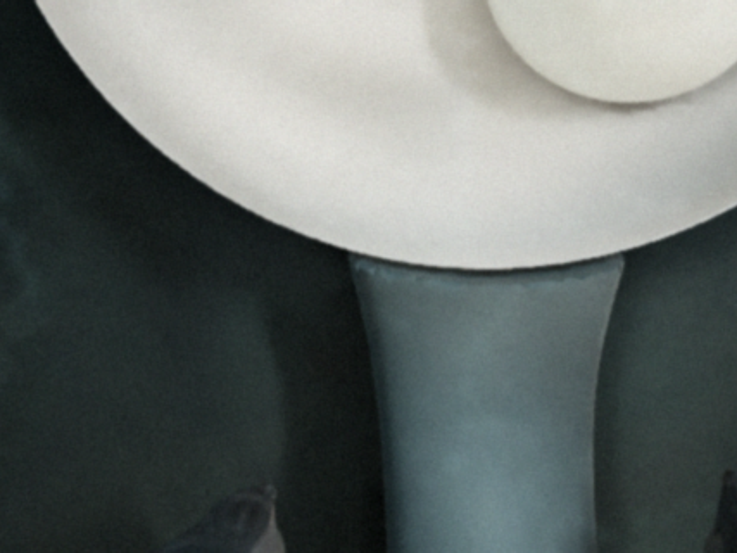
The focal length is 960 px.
What distance is there between the spot at pixel <511, 244> and the spot at pixel <142, 196> (cm)?
Answer: Just about 5.3 cm.
Next, the distance between the spot at pixel <535, 78> and the spot at pixel <732, 363>. [cm]
Answer: Straight line: 5.0 cm.
What's the z-distance of the spot at pixel <655, 502> from the camera (cm)?
Answer: I'd say 13.9 cm.
Depth-wise, which is further back, the spot at pixel <64, 517> or the spot at pixel <511, 244>?
Answer: The spot at pixel <64, 517>, by depth.
Could you estimate how far the spot at pixel <535, 78> is from the camera (cm)?
Answer: That's 12.9 cm.
